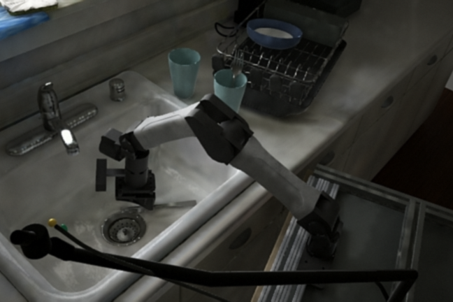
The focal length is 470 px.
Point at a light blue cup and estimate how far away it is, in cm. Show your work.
Location: (185, 87)
Endpoints: (184, 48), (184, 99)
Size in pixels = 99 − 48 = 51 px
Physical size ≈ 14.4 cm
Distance = focal length × physical size ÷ size in pixels = 470 × 14.4 ÷ 51 = 132.7 cm
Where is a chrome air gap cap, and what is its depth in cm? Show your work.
Location: (118, 84)
Endpoints: (117, 77), (117, 101)
Size in pixels = 101 − 77 = 24 px
Physical size ≈ 6.5 cm
Distance = focal length × physical size ÷ size in pixels = 470 × 6.5 ÷ 24 = 127.3 cm
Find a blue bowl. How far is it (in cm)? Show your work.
Location: (271, 44)
Endpoints: (246, 28), (300, 39)
Size in pixels = √((300 − 246)² + (39 − 28)²) = 55 px
Physical size ≈ 17.1 cm
Distance = focal length × physical size ÷ size in pixels = 470 × 17.1 ÷ 55 = 146.1 cm
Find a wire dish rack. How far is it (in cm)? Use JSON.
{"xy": [307, 18], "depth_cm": 152.3}
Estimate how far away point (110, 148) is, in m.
1.143
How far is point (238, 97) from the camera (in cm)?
124.6
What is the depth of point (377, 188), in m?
1.228
